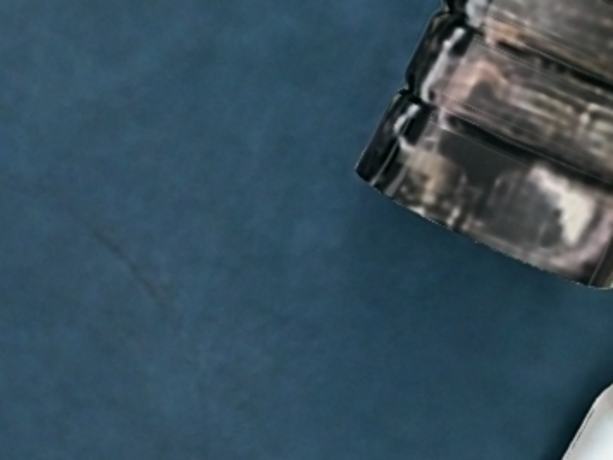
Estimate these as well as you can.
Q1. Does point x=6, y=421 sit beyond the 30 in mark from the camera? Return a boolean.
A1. false

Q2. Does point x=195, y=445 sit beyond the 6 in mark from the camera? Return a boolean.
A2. true

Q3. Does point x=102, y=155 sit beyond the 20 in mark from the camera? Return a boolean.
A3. false

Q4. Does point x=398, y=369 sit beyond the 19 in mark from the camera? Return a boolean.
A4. false

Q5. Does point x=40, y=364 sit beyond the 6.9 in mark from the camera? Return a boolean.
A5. true

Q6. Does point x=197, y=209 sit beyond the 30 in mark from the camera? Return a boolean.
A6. false

